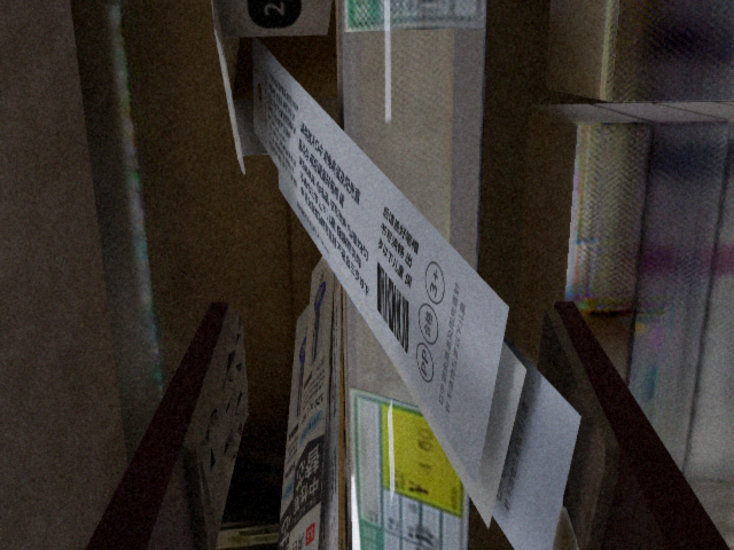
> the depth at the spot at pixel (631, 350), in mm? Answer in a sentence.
In this image, the depth of the spot at pixel (631, 350) is roughly 304 mm.
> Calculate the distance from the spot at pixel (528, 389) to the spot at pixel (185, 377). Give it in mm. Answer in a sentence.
In the real scene, the spot at pixel (528, 389) and the spot at pixel (185, 377) are separated by 54 mm, point to point.
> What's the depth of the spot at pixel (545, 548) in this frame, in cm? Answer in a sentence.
From the viewpoint of this photo, the spot at pixel (545, 548) is 11.6 cm away.
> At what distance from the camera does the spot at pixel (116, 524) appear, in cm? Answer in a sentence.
Relative to the camera, the spot at pixel (116, 524) sits at a depth of 8.8 cm.
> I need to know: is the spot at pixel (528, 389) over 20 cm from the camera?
no
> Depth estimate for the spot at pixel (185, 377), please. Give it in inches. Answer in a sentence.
The distance from the camera to the spot at pixel (185, 377) is 4.5 in.
